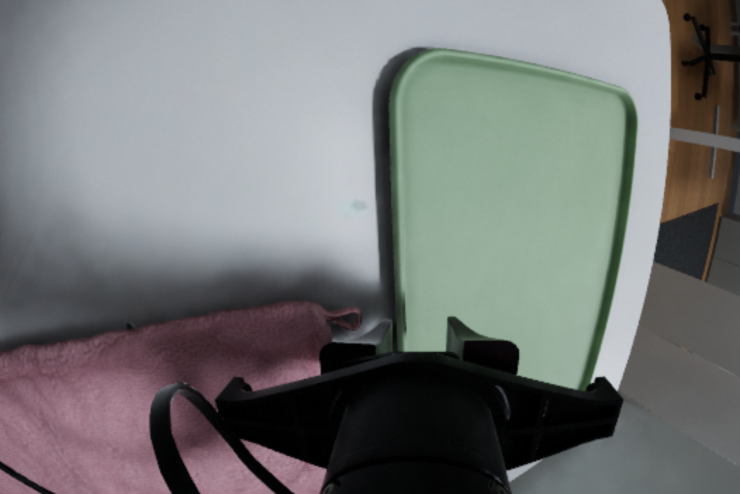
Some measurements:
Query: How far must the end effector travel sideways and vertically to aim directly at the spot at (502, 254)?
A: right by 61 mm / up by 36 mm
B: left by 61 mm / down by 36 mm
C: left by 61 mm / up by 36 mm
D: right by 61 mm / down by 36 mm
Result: A
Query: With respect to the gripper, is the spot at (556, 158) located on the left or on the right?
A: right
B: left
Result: A
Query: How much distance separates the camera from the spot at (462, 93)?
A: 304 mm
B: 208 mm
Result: B
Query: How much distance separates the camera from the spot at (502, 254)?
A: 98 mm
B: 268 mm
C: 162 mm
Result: B
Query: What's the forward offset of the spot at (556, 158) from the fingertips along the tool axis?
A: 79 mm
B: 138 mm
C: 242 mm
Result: A
